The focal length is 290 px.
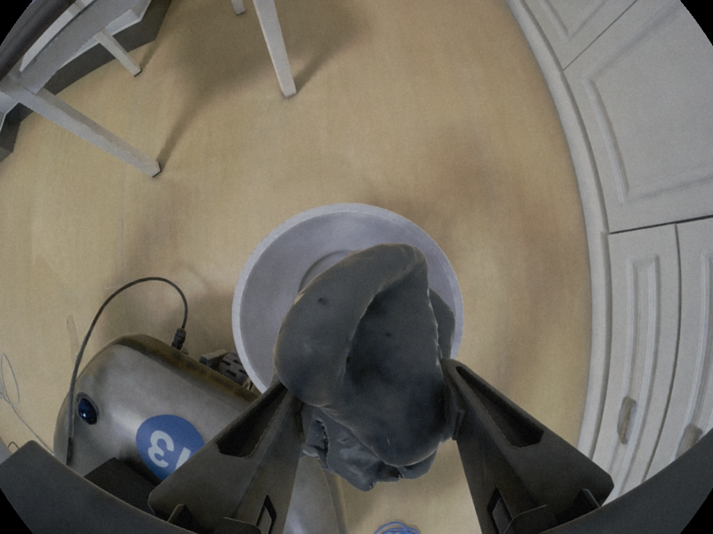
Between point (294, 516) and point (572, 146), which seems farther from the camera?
point (572, 146)

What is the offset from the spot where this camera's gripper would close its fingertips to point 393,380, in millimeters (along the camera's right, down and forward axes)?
(3, -6, -23)

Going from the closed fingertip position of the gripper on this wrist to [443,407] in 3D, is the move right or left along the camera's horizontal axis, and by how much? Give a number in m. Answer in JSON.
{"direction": "right", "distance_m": 0.019}

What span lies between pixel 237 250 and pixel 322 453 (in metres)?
0.46

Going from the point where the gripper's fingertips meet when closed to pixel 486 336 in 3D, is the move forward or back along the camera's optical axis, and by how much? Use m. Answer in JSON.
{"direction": "forward", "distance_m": 0.417}

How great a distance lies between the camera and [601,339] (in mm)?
488

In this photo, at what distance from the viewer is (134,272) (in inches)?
19.44

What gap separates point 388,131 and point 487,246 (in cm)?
29.3

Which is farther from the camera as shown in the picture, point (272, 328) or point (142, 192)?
point (142, 192)

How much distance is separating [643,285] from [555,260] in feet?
0.68

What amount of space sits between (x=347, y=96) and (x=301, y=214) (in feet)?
1.28

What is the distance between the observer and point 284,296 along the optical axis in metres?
0.42

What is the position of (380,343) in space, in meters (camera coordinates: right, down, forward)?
(0.006, 0.020, 0.075)

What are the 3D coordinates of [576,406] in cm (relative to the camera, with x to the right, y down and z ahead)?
(54.8, 34.8, 51.6)

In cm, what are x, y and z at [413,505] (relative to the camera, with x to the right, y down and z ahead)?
(13.2, 55.1, 49.8)

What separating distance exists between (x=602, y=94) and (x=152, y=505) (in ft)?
2.44

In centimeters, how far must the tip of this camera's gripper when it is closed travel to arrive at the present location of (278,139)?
52.8

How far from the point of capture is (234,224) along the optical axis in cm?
50.4

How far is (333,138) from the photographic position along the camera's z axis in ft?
1.69

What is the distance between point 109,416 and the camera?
0.22m

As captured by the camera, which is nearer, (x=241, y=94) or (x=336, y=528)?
(x=336, y=528)

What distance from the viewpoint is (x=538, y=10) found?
427 millimetres

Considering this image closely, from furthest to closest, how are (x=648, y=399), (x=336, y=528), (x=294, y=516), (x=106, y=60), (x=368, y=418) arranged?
(x=106, y=60) → (x=648, y=399) → (x=336, y=528) → (x=294, y=516) → (x=368, y=418)

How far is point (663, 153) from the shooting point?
261 mm

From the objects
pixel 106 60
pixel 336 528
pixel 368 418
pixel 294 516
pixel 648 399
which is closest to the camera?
pixel 368 418

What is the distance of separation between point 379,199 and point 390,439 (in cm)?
48.0

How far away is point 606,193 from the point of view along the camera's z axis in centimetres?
43.0
